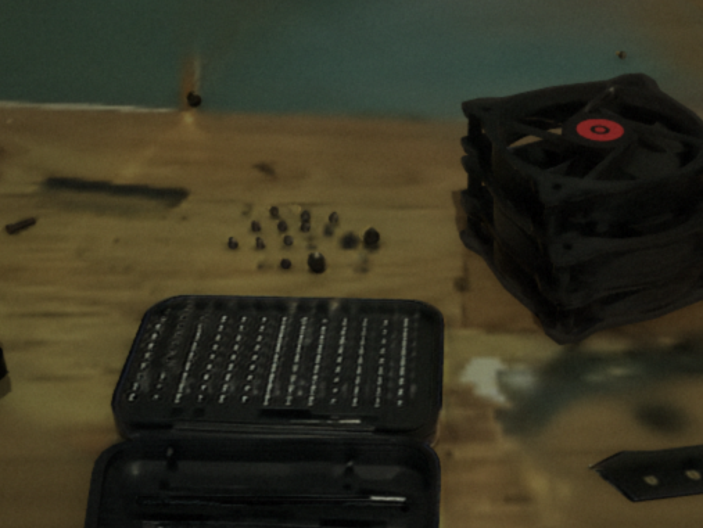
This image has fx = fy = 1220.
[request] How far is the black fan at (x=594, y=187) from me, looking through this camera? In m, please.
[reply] 0.610 meters.
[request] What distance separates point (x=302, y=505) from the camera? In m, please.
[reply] 0.532 meters.
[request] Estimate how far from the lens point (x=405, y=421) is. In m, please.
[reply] 0.567 meters.
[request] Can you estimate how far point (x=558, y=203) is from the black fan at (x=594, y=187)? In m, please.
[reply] 0.022 meters.
